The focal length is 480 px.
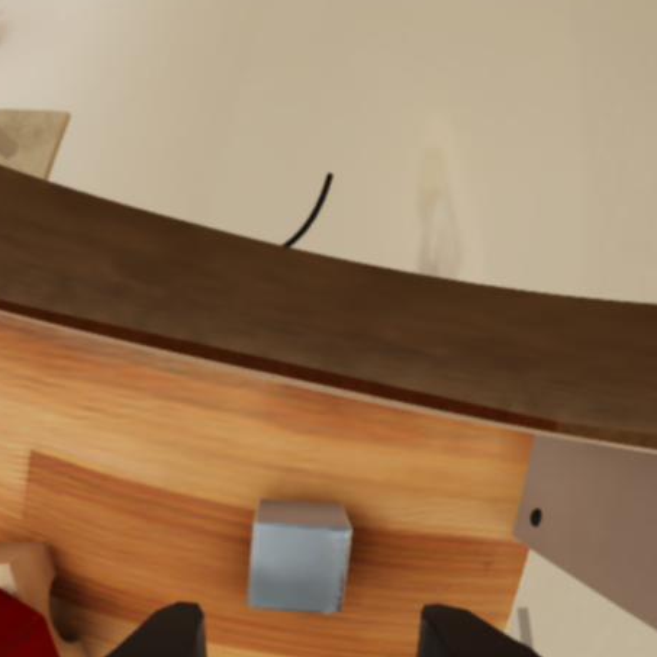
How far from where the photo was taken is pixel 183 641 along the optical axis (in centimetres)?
8.1

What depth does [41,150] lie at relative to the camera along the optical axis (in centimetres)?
68.2

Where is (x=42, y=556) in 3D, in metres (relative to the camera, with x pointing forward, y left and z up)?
(0.144, 0.106, -0.088)

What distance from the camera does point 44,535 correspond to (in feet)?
0.50

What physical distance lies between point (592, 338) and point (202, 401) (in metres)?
0.15

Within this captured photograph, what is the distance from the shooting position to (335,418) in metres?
0.17

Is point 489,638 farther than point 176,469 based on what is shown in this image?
No

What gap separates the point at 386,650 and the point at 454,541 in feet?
0.17

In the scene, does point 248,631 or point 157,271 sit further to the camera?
point 248,631

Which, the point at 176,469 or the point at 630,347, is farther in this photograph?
the point at 176,469

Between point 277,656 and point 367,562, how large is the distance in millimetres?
53

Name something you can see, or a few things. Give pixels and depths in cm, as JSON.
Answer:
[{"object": "blue block", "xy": [305, 557], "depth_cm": 13.1}]

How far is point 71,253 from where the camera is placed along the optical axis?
0.093ft

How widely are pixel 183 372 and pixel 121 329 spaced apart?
2.8cm

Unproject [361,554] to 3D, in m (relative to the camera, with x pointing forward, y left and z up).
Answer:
(0.162, -0.013, -0.083)

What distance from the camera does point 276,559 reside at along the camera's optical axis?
0.13 metres

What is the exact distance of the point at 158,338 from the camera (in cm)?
16.3

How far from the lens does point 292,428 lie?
0.540 feet
